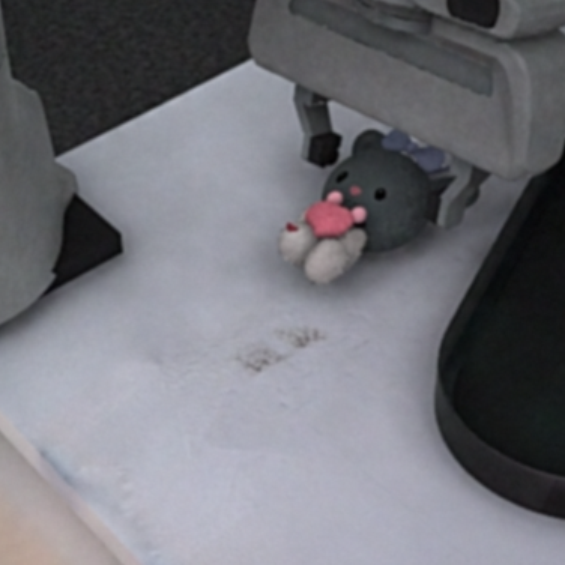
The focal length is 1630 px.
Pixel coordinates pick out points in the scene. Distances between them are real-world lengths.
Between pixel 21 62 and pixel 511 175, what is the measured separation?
66.7 centimetres

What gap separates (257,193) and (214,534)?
25.5 cm

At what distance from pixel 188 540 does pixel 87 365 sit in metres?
0.131

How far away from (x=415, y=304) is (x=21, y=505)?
24.4 centimetres

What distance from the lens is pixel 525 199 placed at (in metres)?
0.942

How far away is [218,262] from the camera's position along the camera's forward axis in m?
0.938

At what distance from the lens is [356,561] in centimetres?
78.7

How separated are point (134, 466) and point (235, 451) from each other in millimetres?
52

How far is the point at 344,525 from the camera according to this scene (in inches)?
31.60

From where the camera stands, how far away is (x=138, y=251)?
0.944 metres

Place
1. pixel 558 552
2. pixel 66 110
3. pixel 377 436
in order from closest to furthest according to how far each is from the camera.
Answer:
pixel 558 552, pixel 377 436, pixel 66 110

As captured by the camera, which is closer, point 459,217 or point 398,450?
point 398,450

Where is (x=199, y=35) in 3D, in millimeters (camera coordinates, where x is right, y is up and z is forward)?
(-73, 216, 1424)

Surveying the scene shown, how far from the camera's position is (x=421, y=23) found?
848 millimetres

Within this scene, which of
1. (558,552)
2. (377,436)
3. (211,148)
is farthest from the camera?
(211,148)

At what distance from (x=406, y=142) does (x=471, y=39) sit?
131mm

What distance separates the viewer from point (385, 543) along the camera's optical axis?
79.5 centimetres

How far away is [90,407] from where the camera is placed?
2.816 ft

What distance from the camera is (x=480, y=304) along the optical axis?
2.982 ft

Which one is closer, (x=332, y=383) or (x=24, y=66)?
(x=332, y=383)

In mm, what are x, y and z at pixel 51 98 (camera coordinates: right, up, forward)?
(-192, 153, 1361)

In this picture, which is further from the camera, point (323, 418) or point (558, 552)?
point (323, 418)

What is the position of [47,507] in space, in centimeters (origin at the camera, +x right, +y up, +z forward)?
(-12.1, -11.6, 83.7)
